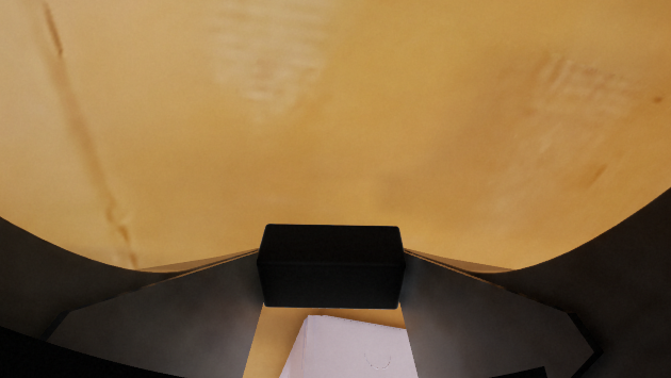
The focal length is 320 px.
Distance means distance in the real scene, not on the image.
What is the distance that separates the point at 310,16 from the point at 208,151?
85 millimetres

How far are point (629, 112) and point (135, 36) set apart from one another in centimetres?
23.2

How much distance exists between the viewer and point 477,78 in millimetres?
148

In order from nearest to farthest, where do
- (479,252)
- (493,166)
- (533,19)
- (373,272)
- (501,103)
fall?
(373,272)
(533,19)
(501,103)
(493,166)
(479,252)

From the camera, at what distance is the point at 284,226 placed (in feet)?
0.392

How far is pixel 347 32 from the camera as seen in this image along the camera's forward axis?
0.449 ft

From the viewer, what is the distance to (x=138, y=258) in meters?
0.217

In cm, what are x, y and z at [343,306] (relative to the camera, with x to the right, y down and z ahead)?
(0.3, 4.3, 11.9)

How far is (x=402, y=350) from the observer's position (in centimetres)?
24.7

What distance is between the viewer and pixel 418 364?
0.096m

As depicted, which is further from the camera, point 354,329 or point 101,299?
point 354,329

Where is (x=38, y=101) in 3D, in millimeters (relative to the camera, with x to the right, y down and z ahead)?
(-141, -41, 154)

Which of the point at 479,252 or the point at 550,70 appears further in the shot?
the point at 479,252

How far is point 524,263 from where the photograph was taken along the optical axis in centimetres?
22.1

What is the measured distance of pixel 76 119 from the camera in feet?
0.524

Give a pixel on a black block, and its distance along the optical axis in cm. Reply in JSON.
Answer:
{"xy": [347, 259], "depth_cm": 10.7}

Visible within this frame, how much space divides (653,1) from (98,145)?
25.9 cm

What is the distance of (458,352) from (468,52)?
0.125 m
